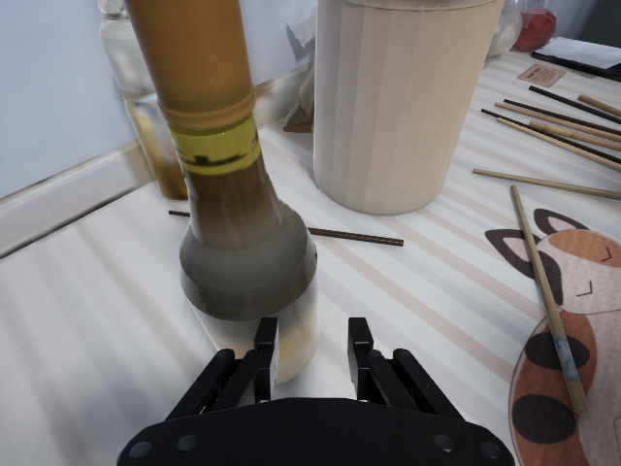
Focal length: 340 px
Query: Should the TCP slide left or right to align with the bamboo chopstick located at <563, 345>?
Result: right
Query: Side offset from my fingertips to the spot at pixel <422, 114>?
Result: right by 0.091 m
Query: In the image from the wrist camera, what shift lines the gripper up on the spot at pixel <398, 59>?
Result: right by 0.064 m, up by 0.141 m
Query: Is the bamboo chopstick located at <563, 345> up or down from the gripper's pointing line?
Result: down
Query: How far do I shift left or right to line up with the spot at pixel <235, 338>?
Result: left by 0.043 m
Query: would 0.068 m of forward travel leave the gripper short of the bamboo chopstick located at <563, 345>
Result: yep
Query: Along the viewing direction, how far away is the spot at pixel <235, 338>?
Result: 0.190 m
